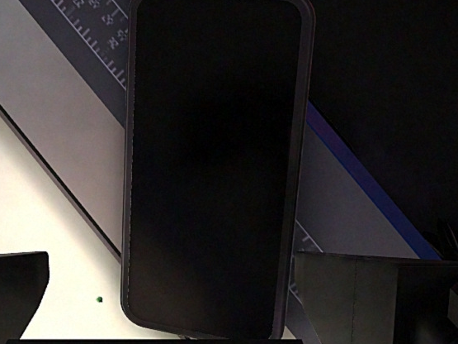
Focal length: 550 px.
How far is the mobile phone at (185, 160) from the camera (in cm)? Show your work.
Real span ~ 8.0 cm
Edges: (123, 158), (301, 165)
Span in the image = sqrt((301 - 123)**2 + (165 - 158)**2) = 178 px
Depth = focal length * real span / span in the image = 550 * 8.0 / 178 = 24.7 cm
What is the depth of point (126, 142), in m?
0.252
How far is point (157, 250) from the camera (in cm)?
25.7
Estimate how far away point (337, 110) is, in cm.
96.4
